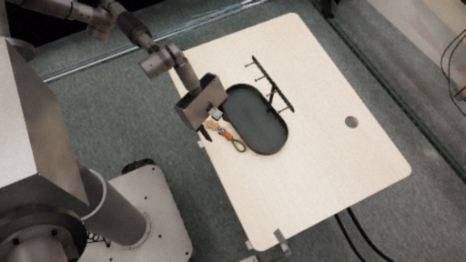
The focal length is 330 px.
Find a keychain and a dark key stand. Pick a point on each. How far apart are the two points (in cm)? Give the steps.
Keychain: pixel (224, 134), depth ~ 116.2 cm
Dark key stand: pixel (268, 125), depth ~ 119.2 cm
Gap across the image ~ 15.9 cm
Depth gap = 119.2 - 116.2 = 3.0 cm
Total distance = sqrt(gap across the image**2 + depth gap**2) = sqrt(15.9**2 + 3.0**2) = 16.2 cm
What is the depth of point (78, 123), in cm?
201.1
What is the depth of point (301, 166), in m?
1.129
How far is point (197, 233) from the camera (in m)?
1.753
